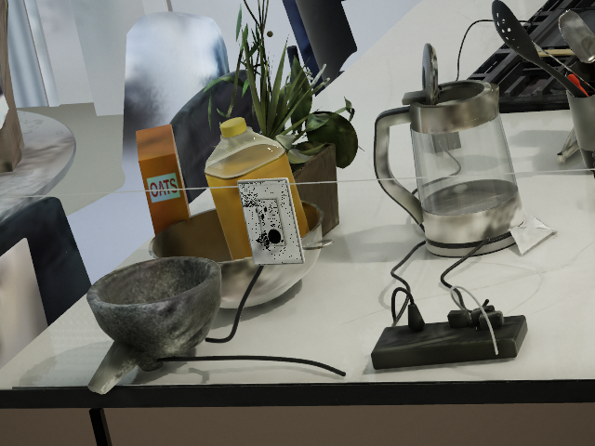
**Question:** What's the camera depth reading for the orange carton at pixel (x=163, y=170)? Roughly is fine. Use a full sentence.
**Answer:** The depth of the orange carton at pixel (x=163, y=170) is 4.4 m.

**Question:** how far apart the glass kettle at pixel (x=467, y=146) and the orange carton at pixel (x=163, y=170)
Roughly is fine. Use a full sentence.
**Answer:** As the crow flies, the glass kettle at pixel (x=467, y=146) to the orange carton at pixel (x=163, y=170) is 0.5 m.

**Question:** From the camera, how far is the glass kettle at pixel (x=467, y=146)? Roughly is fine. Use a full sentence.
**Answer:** Judging by eye, the glass kettle at pixel (x=467, y=146) is 4.2 m from the camera.

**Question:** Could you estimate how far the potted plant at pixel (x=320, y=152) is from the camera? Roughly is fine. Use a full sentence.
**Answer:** The potted plant at pixel (x=320, y=152) has a depth from the camera of 4.5 m.

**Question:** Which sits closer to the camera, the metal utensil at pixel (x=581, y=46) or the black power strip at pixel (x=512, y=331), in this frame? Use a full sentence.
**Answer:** Comparing how far the metal utensil at pixel (x=581, y=46) and the black power strip at pixel (x=512, y=331) are from the camera, the nearer is the black power strip.

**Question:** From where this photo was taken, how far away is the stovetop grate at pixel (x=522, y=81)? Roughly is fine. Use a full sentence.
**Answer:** The distance between the lens and the stovetop grate at pixel (x=522, y=81) is 5.0 m.

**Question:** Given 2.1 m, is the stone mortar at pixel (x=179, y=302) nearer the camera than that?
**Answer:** no

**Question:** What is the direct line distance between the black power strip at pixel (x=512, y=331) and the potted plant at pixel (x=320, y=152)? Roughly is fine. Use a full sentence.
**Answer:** The black power strip at pixel (x=512, y=331) and the potted plant at pixel (x=320, y=152) are 0.7 m apart.

